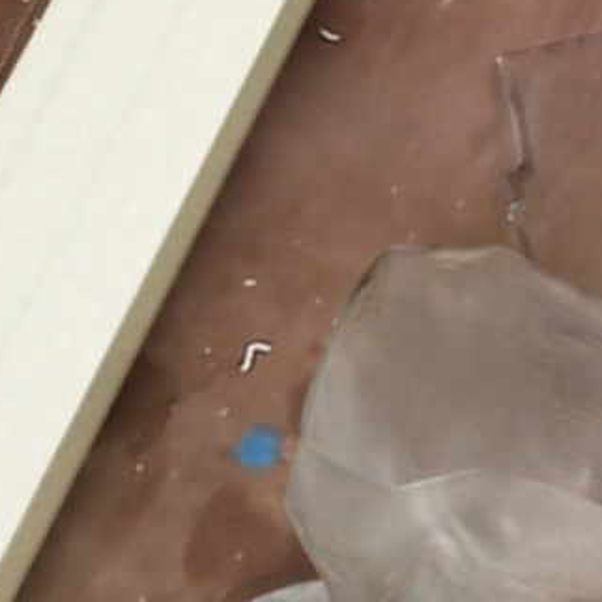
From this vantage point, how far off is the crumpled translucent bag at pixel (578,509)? 649mm
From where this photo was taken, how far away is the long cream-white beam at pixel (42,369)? 743mm
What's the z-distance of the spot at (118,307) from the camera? 751mm
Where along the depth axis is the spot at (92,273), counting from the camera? 755mm
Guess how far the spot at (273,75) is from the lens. 817mm
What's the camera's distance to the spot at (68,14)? 788mm
